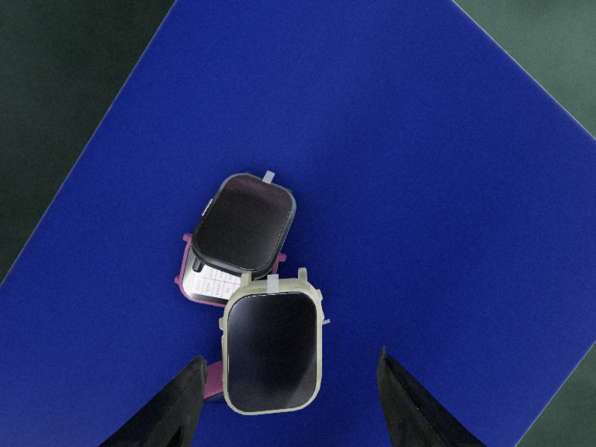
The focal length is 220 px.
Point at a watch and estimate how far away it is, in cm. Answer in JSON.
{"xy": [256, 344], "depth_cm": 8.8}
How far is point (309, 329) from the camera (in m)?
0.090
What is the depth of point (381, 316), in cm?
14.9
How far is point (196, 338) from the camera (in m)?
0.138
